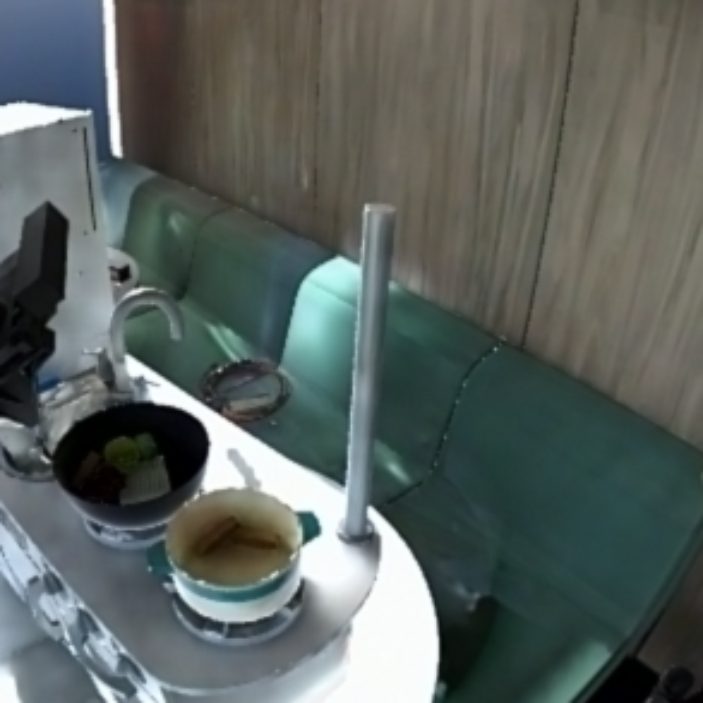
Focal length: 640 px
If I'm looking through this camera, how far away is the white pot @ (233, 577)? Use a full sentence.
The z-distance from the camera to the white pot @ (233, 577) is 1.9 feet.
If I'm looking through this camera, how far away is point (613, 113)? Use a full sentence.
The z-distance from the camera to point (613, 113) is 4.5 feet.
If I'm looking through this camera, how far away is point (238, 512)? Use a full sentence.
The z-distance from the camera to point (238, 512) is 2.0 feet.
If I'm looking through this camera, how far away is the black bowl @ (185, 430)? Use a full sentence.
The z-distance from the camera to the black bowl @ (185, 430) is 2.3 feet.
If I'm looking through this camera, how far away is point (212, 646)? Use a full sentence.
The z-distance from the camera to point (212, 646) is 1.7 feet.
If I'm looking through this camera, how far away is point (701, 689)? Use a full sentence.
The z-distance from the camera to point (701, 689) is 4.1 feet.
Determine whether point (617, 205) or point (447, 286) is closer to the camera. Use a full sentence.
Between point (617, 205) and point (447, 286), the lens is nearest to point (617, 205).
